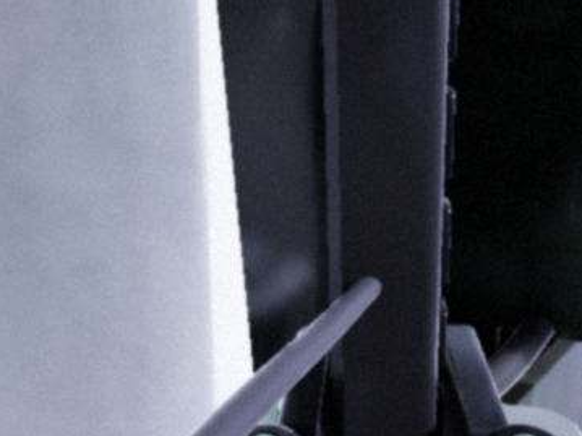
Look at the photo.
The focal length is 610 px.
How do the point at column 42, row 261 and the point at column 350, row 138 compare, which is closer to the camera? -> the point at column 350, row 138
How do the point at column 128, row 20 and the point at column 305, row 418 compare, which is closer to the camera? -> the point at column 305, row 418
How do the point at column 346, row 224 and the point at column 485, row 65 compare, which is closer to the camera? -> the point at column 346, row 224
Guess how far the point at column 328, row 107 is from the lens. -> approximately 8.3 centimetres
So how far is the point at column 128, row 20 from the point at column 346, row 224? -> approximately 16.0 centimetres
